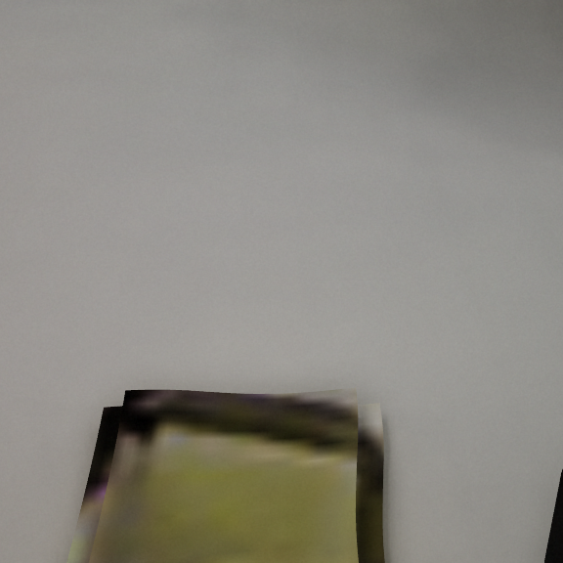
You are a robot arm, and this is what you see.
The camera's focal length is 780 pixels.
gripper to the spot at pixel (321, 425): go left or go right?
A: right
B: left
-> A
Gripper pointing at the spot at pixel (158, 408) with under 4 centimeters of offset from its axis?
A: No
B: Yes
-> B
Approach-axis distance from fingertips to the spot at pixel (321, 425), please.
A: 2 centimeters
B: 3 centimeters
-> B
Compute the distance along the gripper's forward axis from the finger tips to the spot at pixel (226, 503).
A: 4 centimeters
B: 2 centimeters
-> B
Where along the depth axis is the spot at pixel (158, 408), counting from the camera?
A: 11 centimeters
B: 7 centimeters
-> A
